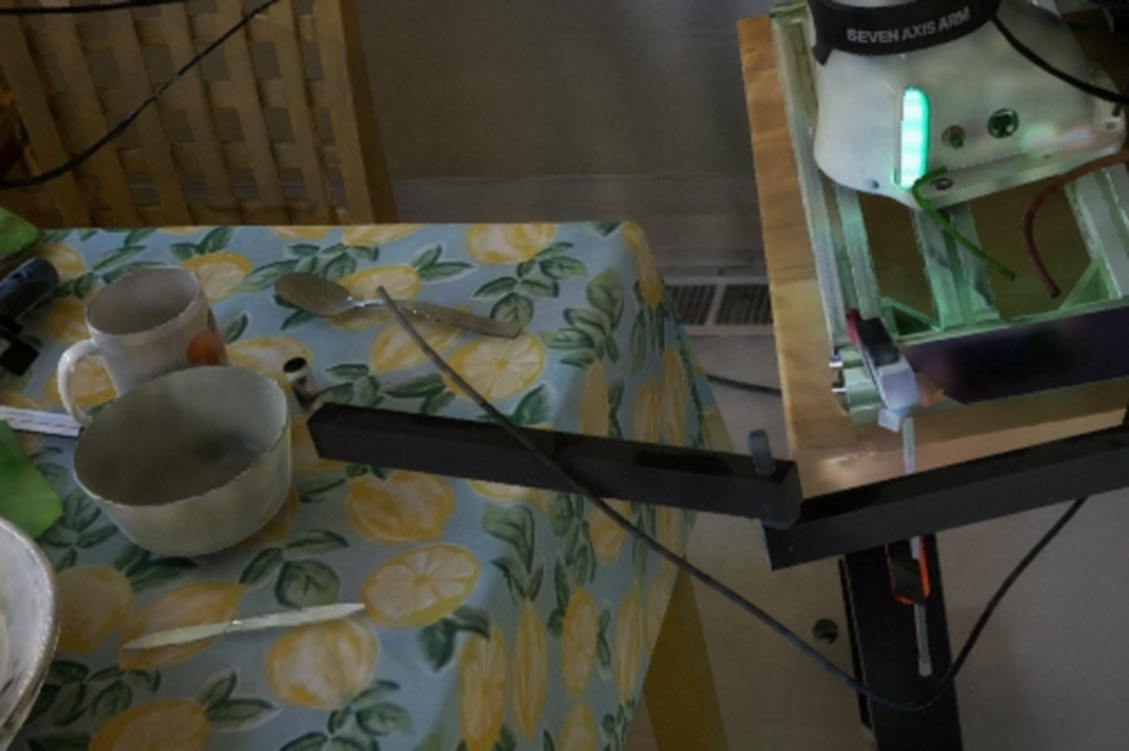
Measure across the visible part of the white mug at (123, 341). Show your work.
Actual span ~ 11.2 cm
Edges: (58, 370), (209, 305)
Span in the image = sqrt((209 - 58)**2 + (370 - 305)**2) = 164 px
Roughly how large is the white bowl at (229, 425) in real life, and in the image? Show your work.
Actual span ~ 14.4 cm
Edges: (72, 460), (290, 460)
Span in the image = 290 - 72 = 218 px
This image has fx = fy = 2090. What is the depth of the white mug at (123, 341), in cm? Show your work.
Distance from the camera = focal length * actual span / span in the image = 2090 * 11.2 / 164 = 142.7 cm
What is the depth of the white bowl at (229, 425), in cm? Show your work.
Distance from the camera = focal length * actual span / span in the image = 2090 * 14.4 / 218 = 138.1 cm
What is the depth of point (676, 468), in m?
0.98
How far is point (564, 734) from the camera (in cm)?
144.6
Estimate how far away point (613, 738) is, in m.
1.56
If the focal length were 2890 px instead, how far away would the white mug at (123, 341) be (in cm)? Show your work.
Distance from the camera = focal length * actual span / span in the image = 2890 * 11.2 / 164 = 197.4 cm
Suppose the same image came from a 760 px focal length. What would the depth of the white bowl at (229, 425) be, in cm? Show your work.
Distance from the camera = focal length * actual span / span in the image = 760 * 14.4 / 218 = 50.2 cm
